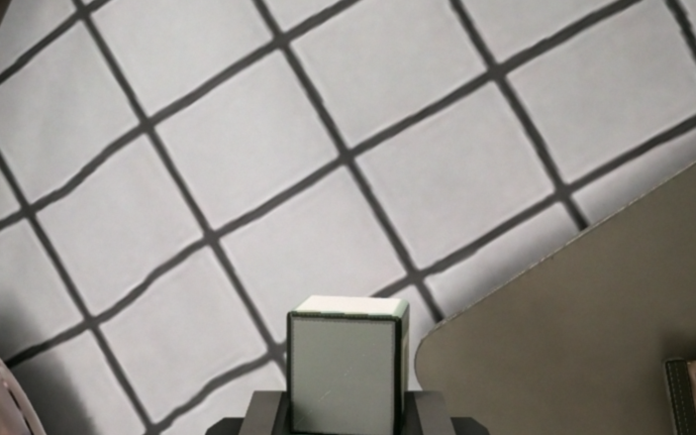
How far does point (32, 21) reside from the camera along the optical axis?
0.840ft

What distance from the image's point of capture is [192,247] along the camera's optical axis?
0.833 feet

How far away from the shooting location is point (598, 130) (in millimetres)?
230

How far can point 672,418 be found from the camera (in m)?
0.211

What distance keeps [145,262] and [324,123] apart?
0.225 feet

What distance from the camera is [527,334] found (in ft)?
0.738

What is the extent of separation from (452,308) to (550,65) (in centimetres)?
7.2

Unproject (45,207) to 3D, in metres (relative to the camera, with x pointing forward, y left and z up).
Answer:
(0.261, 0.092, 0.003)

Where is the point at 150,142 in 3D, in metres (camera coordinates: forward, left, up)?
(0.253, 0.058, 0.022)

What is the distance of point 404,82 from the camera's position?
238mm

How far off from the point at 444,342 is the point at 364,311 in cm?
8.9

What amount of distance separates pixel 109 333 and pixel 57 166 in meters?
0.052

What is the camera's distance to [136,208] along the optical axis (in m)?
0.256

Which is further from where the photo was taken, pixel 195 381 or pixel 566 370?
pixel 195 381

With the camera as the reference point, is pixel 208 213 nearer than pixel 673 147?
No

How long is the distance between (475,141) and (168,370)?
0.114m

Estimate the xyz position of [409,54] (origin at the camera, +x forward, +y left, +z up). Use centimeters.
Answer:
(23.7, -1.7, 4.5)

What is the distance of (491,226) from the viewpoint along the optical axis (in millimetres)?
238

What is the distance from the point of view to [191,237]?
9.99 inches

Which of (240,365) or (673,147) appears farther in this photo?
(240,365)

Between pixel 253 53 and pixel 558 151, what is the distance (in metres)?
0.090
